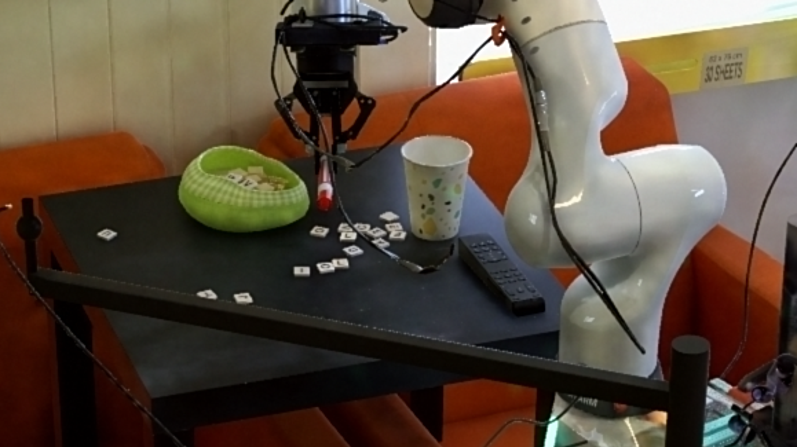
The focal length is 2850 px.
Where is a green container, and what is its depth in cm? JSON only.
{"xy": [200, 187], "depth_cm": 360.3}
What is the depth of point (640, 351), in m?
3.070
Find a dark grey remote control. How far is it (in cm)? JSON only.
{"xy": [481, 248], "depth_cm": 351.0}
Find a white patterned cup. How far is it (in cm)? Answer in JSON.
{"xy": [432, 167], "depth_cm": 350.8}
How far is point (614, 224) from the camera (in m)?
3.052
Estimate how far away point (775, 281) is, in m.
3.957
